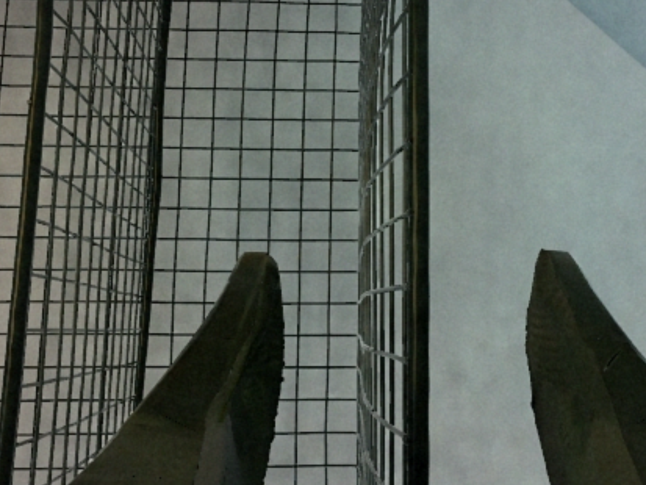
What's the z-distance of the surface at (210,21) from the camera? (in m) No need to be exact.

around 0.40 m

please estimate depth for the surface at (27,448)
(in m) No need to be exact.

around 0.38 m

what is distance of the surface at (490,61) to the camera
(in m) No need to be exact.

around 0.39 m

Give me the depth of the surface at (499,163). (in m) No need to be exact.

around 0.39 m

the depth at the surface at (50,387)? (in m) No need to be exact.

around 0.38 m

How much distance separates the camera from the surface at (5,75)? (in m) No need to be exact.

around 0.39 m

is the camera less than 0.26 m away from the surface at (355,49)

no

